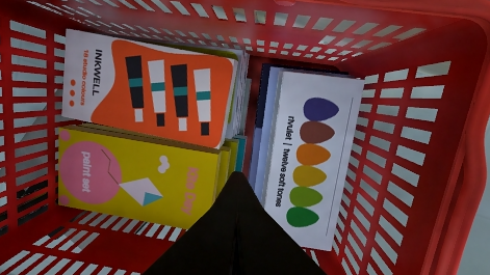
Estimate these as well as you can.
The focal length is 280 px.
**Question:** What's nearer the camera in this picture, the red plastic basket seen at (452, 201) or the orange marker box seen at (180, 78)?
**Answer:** the red plastic basket

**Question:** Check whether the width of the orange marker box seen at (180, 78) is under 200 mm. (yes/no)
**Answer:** yes

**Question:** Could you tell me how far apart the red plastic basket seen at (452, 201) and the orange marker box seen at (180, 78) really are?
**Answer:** 287 mm

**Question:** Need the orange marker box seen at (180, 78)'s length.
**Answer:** 217 mm

